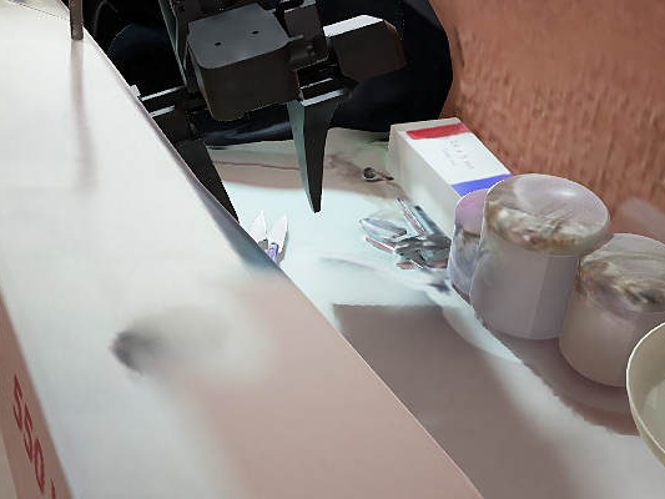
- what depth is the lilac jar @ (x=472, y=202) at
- 641 mm
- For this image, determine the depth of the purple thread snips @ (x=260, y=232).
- 684 mm
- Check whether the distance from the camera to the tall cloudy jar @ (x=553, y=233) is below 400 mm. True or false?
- False
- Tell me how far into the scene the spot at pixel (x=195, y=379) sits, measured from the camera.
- 265 mm
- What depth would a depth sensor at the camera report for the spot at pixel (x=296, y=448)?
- 249 mm
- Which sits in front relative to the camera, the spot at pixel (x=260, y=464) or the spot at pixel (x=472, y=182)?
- The spot at pixel (x=260, y=464)
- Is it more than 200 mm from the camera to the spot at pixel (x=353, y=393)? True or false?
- True
